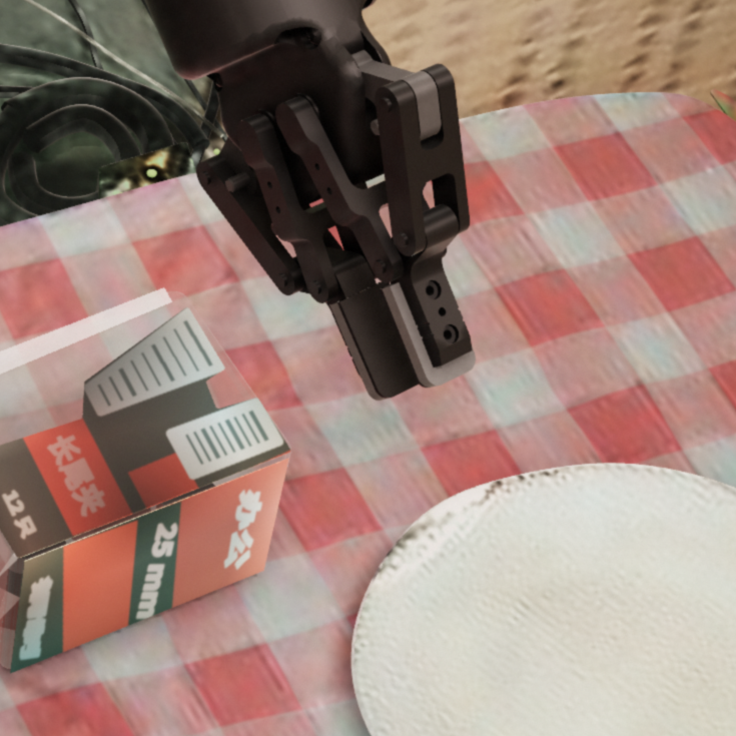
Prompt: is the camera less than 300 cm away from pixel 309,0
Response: yes

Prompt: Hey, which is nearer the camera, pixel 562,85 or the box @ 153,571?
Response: the box @ 153,571

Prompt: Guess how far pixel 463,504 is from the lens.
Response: 110.3 cm

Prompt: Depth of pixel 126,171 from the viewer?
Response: 219.4 cm

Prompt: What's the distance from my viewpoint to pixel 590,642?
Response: 109.0 cm

